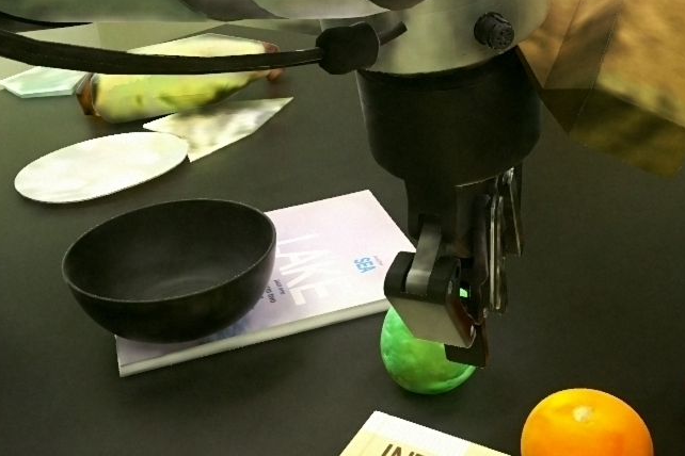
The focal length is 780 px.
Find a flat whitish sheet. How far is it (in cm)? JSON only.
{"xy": [200, 133], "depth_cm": 107.4}
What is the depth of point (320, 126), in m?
1.084
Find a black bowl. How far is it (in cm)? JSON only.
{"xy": [168, 279], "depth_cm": 69.4}
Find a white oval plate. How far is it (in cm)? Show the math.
Position in the image: (104, 162)
Endpoints: (17, 190), (185, 142)
Apparent size = √((185 − 17)² + (190 − 142)²) = 175 px
True size ≈ 21.2 cm
Depth = focal length × true size / apparent size = 780 × 21.2 / 175 = 94.5 cm
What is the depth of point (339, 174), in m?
0.930
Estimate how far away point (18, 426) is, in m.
0.556
